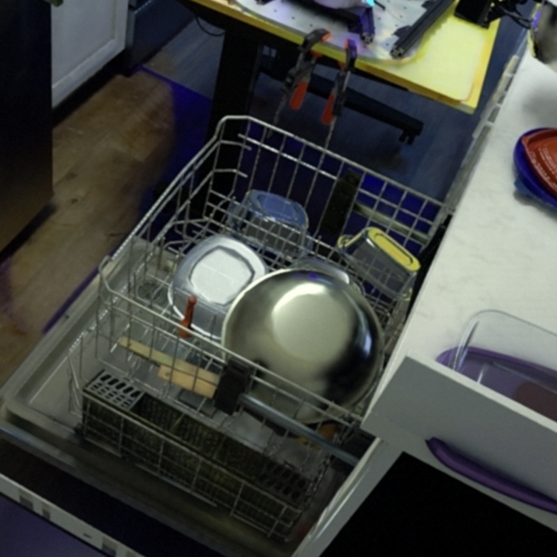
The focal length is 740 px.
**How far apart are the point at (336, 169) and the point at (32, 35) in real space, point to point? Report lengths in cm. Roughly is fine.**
The distance is about 117 cm.

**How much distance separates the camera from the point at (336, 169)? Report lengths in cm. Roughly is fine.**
Around 248 cm.

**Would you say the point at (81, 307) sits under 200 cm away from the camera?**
yes

